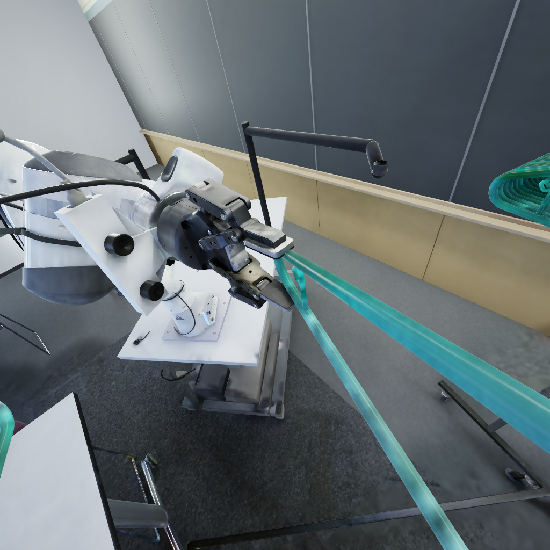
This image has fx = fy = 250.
[INFO] camera distance difference point x=129, y=428 vs the green hanger seen at x=427, y=346: 1.49 meters
[INFO] camera distance difference point x=413, y=170 vs point x=105, y=178: 1.27 meters
[INFO] camera distance difference point x=184, y=460 vs point x=397, y=332: 1.31 meters
[INFO] camera distance difference point x=225, y=428 vs point x=294, y=480: 0.22 meters
